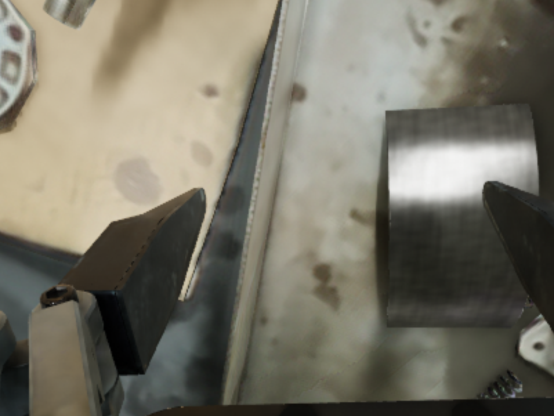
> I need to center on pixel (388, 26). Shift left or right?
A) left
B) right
B
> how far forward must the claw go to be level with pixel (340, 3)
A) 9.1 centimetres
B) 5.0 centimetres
A
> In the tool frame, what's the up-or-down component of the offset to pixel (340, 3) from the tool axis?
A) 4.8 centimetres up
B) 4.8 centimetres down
A
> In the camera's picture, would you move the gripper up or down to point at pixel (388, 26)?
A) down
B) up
B
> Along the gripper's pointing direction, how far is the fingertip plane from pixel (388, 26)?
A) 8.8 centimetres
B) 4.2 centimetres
A
